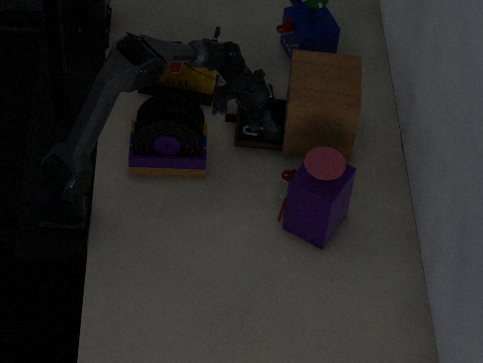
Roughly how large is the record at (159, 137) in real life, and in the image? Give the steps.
True size ≈ 14.4 cm
Edge pixels: (133, 136), (200, 139)
Apparent size = √((200 − 133)² + (139 − 136)²) = 67 px
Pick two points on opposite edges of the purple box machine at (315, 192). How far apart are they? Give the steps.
True size ≈ 16.3 cm
Edge pixels: (281, 174), (347, 209)
Apparent size = √((347 − 281)² + (209 − 174)²) = 75 px
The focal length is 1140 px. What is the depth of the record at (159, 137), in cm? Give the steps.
Distance from the camera = focal length × true size / apparent size = 1140 × 14.4 / 67 = 245.0 cm
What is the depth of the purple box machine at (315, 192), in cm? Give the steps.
Distance from the camera = focal length × true size / apparent size = 1140 × 16.3 / 75 = 247.8 cm
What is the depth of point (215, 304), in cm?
229.1
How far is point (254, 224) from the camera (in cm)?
242.9
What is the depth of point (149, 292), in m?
2.302
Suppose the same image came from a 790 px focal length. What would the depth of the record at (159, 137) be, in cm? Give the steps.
Distance from the camera = focal length × true size / apparent size = 790 × 14.4 / 67 = 169.8 cm
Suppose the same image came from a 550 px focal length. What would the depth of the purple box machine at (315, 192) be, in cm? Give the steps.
Distance from the camera = focal length × true size / apparent size = 550 × 16.3 / 75 = 119.5 cm
